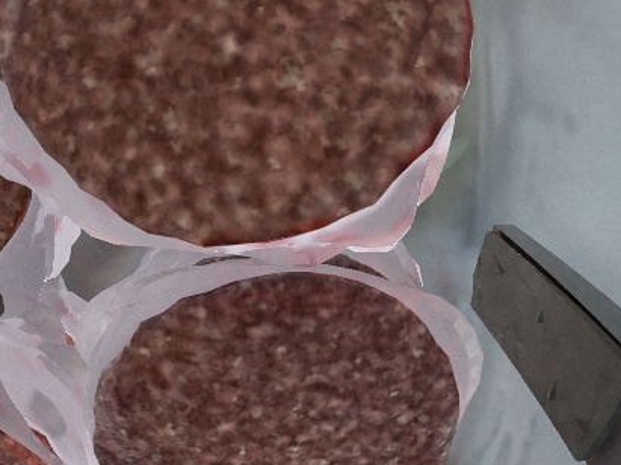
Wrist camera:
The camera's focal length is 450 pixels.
1. The surface at (91, 20) is how far from the camera? Give it in centimetres.
From the lens, the surface at (91, 20) is about 8.5 centimetres away.
2. Kindly provide the distance between the surface at (236, 231) and the surface at (97, 52). Give it in centimetres.
The direct distance between the surface at (236, 231) and the surface at (97, 52) works out to 5.2 centimetres.
3. In this image, which is closer: the surface at (437, 56) or the surface at (520, 65)?
Weighing the surface at (437, 56) against the surface at (520, 65) for camera distance, the nearer is the surface at (437, 56).
4. From the surface at (97, 406), how far is the surface at (437, 56)? Give it in centimetres.
The straight-line distance between the surface at (97, 406) and the surface at (437, 56) is 13.6 centimetres.
